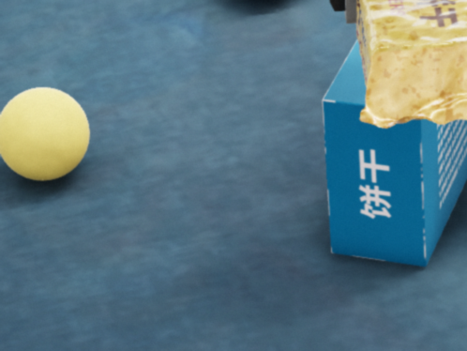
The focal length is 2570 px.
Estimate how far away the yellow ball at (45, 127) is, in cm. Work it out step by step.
Physical span ≈ 4.8 cm
Edges: (45, 87), (45, 180)
Span in the image = 180 − 87 = 93 px
Depth = focal length × physical span ÷ span in the image = 2570 × 4.8 ÷ 93 = 132.6 cm
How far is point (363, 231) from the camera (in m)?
1.265
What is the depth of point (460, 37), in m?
1.082
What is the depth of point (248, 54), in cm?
144.6
